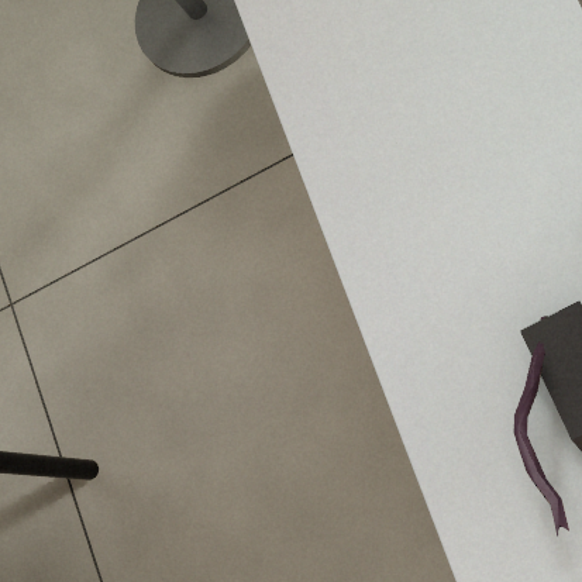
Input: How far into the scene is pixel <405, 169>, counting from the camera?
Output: 93 cm
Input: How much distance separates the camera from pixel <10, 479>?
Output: 183 cm
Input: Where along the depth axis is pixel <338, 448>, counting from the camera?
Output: 170 cm
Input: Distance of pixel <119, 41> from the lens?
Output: 196 cm
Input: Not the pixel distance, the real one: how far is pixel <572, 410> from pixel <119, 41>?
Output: 125 cm
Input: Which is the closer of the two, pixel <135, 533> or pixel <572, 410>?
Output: pixel <572, 410>
